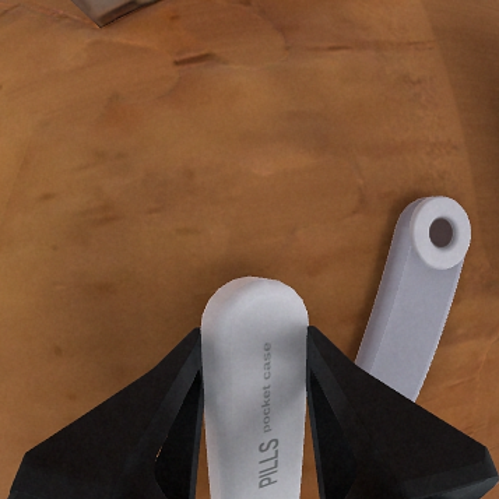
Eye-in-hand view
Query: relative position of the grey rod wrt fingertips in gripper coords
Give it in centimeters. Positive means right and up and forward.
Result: 6.4, 0.8, 1.8
